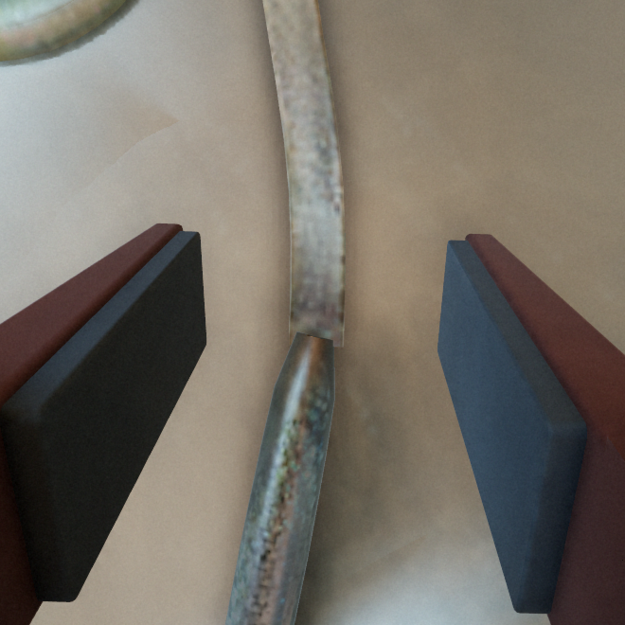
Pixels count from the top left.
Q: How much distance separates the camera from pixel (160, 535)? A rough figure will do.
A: about 0.16 metres
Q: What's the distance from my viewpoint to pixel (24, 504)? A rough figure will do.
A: about 0.05 metres
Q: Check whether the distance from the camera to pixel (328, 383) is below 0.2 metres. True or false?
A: true
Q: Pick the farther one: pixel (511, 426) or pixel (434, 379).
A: pixel (434, 379)
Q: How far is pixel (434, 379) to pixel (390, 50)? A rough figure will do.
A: about 0.08 metres
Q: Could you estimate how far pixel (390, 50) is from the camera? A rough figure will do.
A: about 0.15 metres
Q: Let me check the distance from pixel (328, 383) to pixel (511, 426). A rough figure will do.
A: about 0.08 metres
